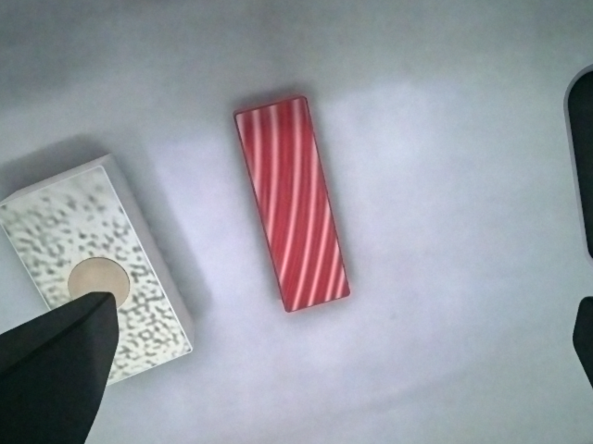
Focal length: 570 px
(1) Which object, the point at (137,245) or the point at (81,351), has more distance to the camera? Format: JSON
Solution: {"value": "point at (137,245)"}
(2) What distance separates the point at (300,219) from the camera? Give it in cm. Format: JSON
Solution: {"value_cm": 20.0}
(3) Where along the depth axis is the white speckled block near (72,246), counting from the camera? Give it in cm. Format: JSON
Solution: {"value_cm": 17.8}
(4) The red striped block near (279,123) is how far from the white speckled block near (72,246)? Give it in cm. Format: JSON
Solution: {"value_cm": 7.7}
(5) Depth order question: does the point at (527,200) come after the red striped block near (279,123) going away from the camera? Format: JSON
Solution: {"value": true}
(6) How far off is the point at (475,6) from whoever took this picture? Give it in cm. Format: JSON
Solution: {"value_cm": 19.9}
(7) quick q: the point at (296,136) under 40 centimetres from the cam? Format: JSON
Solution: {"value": true}
